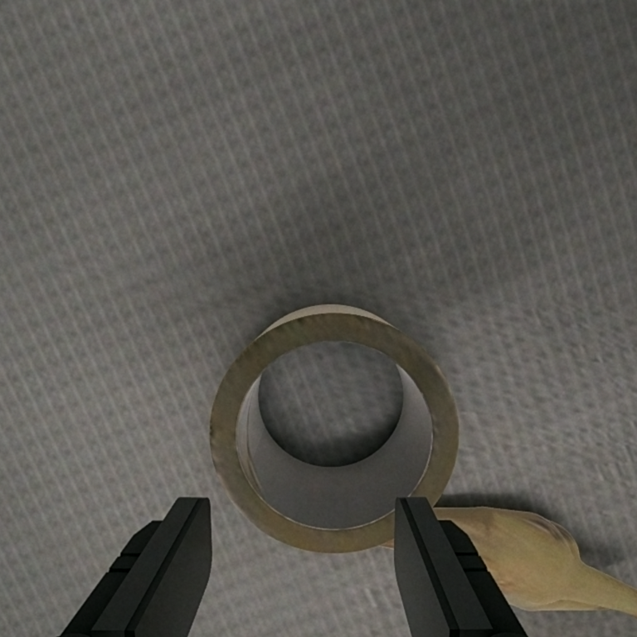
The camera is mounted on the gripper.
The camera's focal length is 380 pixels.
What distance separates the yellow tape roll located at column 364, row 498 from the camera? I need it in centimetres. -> 17.0 centimetres
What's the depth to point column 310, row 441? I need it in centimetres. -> 20.3 centimetres
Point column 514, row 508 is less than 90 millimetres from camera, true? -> no
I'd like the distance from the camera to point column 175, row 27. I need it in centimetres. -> 18.2 centimetres
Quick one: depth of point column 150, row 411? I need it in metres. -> 0.202 metres
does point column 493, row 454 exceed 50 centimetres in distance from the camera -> no
